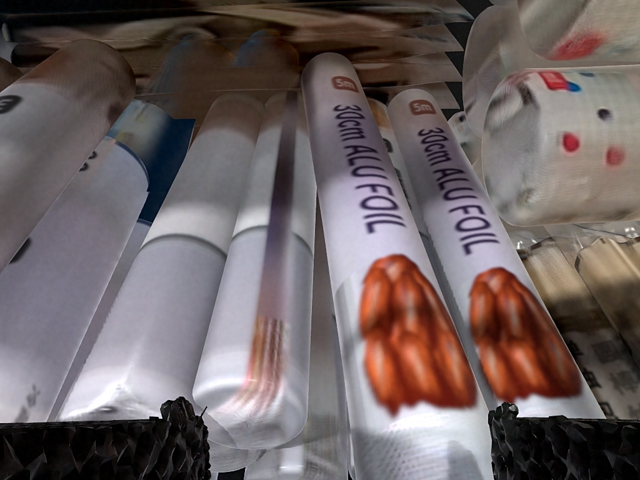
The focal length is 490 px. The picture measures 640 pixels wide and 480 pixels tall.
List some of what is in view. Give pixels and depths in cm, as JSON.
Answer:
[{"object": "foil roll", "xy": [434, 380], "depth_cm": 12.0}]

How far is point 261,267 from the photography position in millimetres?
197

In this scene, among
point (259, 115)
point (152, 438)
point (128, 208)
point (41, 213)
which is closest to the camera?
point (152, 438)

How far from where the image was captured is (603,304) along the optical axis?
0.652ft

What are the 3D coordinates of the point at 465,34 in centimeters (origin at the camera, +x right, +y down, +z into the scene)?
(12.5, -17.7, 42.4)

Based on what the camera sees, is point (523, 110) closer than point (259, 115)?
Yes

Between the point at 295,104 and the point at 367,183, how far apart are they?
6.05 inches

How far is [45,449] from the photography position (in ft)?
0.143

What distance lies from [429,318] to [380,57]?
0.809 ft

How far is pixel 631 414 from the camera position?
172 millimetres

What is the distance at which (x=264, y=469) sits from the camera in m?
0.187

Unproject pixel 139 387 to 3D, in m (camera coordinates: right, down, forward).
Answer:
(-0.055, 0.045, 0.150)

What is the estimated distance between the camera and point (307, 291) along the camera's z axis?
204 mm

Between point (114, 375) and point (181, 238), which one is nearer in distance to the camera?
point (114, 375)

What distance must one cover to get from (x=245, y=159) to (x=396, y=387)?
0.183 metres

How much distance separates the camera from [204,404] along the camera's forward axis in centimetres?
16.2

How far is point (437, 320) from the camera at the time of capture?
0.452 feet
